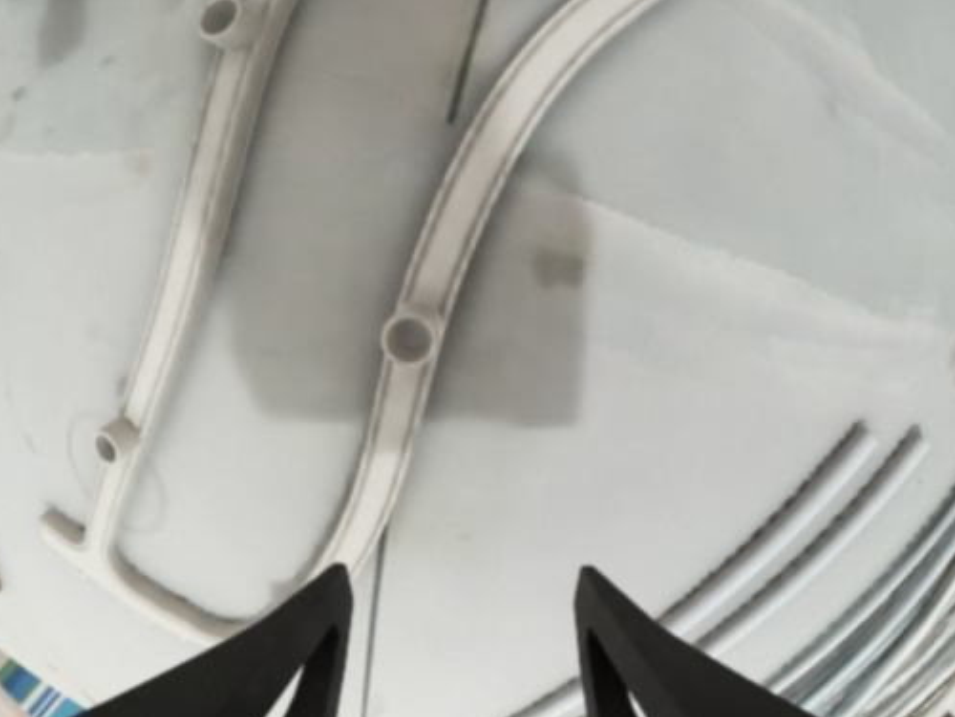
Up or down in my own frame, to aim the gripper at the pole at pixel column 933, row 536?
down
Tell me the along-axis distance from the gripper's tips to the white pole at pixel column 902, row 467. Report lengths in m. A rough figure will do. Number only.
0.04
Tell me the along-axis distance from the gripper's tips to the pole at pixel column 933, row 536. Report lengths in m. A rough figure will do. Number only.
0.04
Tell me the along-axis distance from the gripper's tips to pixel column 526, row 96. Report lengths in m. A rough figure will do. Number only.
0.04
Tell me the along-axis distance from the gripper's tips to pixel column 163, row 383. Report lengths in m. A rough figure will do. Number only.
0.05
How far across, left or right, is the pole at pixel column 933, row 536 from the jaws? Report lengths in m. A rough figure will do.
right 0.25
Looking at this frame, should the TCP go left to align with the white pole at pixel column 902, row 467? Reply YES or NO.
NO.
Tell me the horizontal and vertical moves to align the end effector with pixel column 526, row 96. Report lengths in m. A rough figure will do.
right 0.02; up 0.11
